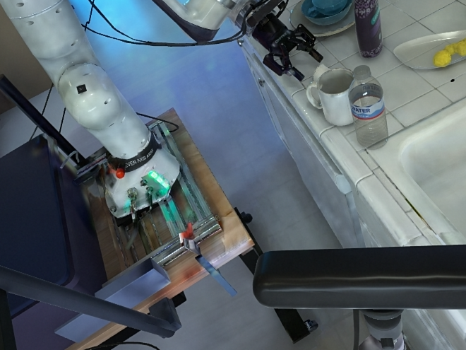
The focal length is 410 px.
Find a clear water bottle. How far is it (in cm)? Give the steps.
Position in the image: (369, 131)
Edge pixels: (351, 114), (385, 109)
Size in the image = √((385 − 351)² + (114 − 109)²) = 34 px
Real size ≈ 6.2 cm
Distance from the camera = focal length × real size ÷ size in the image = 410 × 6.2 ÷ 34 = 74.8 cm
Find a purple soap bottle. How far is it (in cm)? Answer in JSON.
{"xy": [366, 28], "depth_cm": 94.8}
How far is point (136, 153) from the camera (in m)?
0.995
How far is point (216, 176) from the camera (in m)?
2.187
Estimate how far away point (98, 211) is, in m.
1.188
